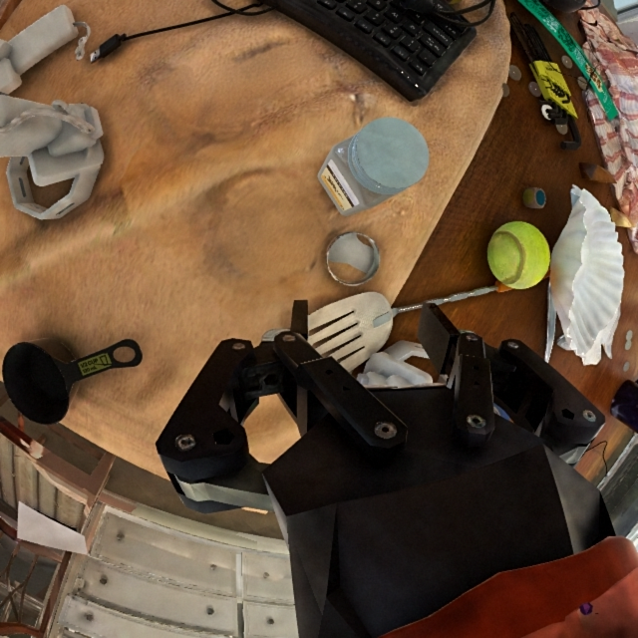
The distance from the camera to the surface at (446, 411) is 8.8 cm.
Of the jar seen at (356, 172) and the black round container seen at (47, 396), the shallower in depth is the jar.
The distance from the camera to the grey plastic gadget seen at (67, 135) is 14.9 cm.
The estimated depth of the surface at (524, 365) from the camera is 10.8 cm.
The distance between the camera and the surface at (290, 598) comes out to 108.4 cm.
